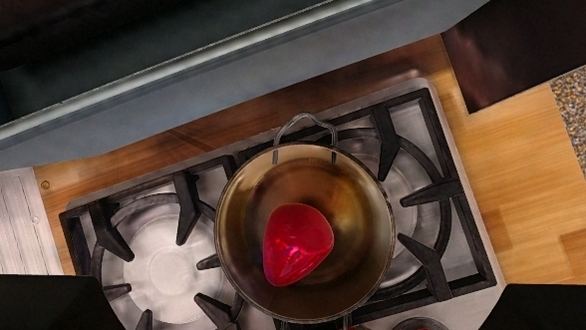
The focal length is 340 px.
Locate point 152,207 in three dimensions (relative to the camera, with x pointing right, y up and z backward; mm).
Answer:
(-103, -31, -255)

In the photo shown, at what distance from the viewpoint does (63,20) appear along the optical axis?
135 mm

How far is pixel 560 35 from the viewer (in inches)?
5.17

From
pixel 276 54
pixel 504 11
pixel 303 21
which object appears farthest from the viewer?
pixel 504 11

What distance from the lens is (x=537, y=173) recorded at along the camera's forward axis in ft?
0.762

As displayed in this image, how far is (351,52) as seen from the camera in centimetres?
16.4

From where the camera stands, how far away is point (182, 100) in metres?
0.145

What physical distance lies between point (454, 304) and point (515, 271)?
50mm

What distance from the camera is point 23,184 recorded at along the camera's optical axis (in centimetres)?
28.2

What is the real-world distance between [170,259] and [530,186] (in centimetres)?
25.4

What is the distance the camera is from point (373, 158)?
0.762 feet

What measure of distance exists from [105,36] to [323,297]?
18.0 centimetres

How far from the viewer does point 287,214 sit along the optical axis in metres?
0.190

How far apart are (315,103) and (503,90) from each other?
119mm

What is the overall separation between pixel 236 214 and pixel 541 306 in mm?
180

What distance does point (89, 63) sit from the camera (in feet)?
0.552

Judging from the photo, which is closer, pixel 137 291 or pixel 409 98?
pixel 409 98

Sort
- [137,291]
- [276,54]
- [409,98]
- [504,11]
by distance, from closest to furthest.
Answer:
[276,54] → [504,11] → [409,98] → [137,291]

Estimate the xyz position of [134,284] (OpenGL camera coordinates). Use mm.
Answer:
(-114, -85, -250)

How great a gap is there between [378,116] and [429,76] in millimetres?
60

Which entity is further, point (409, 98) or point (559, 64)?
point (409, 98)

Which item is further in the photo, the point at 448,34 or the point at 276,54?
the point at 448,34

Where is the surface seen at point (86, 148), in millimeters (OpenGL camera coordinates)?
(-105, 9, -178)
